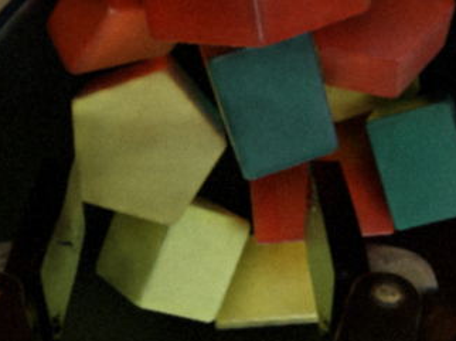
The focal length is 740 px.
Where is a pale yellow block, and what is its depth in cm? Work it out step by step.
Position in the image: (197, 285)
Opposite edges: (109, 227), (231, 275)
Size in the image = sqrt((231 - 109)^2 + (275 - 227)^2) = 131 px
True size ≈ 4.2 cm
Depth = focal length * true size / size in the image = 740 * 4.2 / 131 = 23.7 cm
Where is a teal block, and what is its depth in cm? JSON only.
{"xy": [425, 164], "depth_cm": 20.5}
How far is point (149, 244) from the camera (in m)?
0.219
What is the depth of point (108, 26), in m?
0.173
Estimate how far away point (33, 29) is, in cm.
19.3
